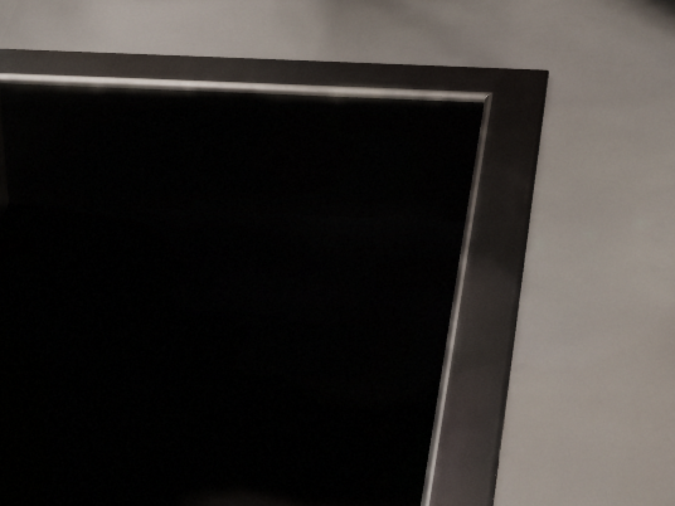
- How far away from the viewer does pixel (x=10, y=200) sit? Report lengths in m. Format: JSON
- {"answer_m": 1.137}
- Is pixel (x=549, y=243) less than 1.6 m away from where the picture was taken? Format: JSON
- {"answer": true}
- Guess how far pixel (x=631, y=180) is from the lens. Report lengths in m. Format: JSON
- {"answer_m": 1.053}
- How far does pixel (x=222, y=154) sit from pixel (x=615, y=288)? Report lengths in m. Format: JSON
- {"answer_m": 0.169}
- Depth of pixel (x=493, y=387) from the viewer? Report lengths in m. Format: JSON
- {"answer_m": 0.957}
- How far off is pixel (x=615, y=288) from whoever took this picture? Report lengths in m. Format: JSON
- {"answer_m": 1.001}
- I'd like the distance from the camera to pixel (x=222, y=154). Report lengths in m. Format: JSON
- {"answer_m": 1.119}
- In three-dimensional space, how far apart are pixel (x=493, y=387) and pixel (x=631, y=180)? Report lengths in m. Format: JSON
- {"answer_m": 0.121}
